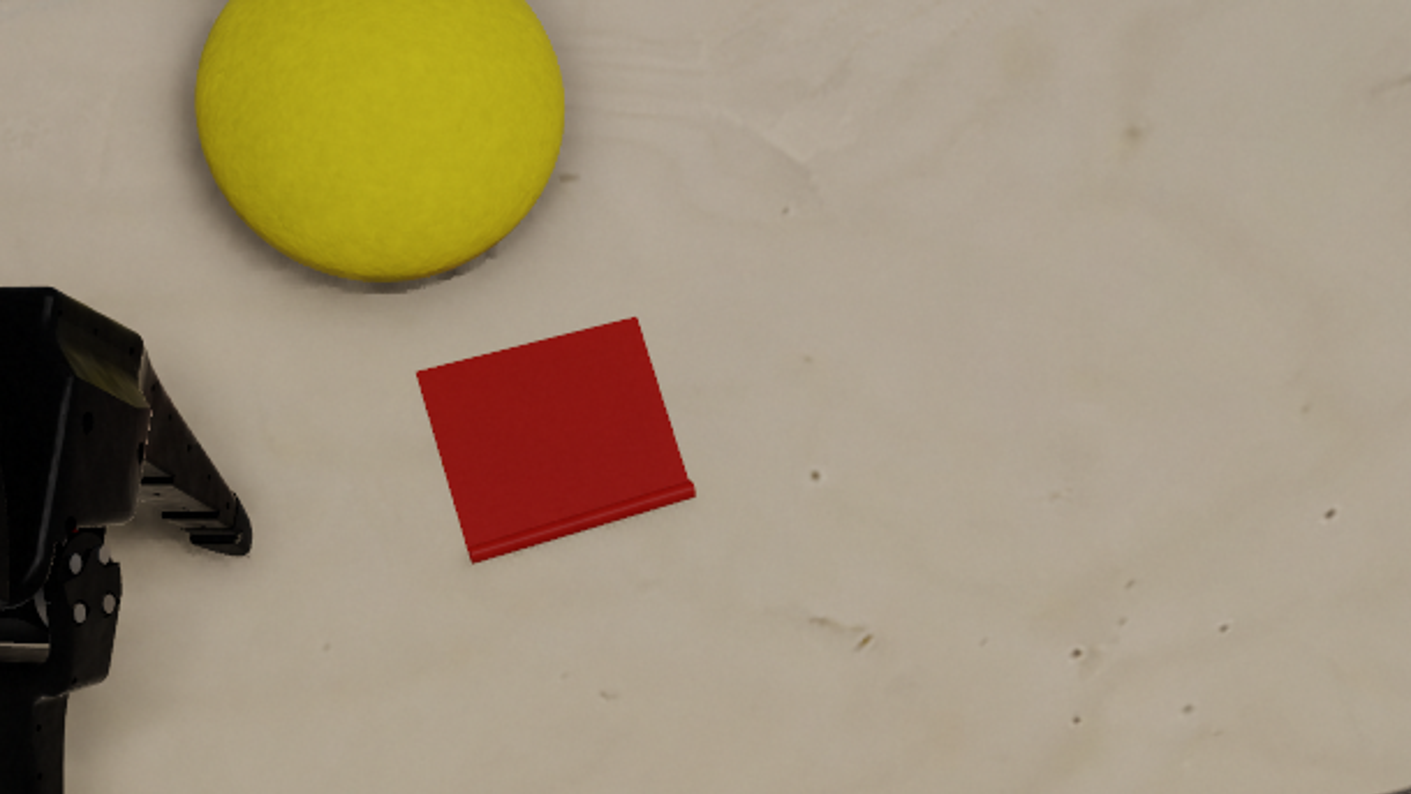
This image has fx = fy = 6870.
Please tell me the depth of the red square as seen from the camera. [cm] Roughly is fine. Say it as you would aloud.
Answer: one hundred forty-four centimetres
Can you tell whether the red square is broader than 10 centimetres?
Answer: no
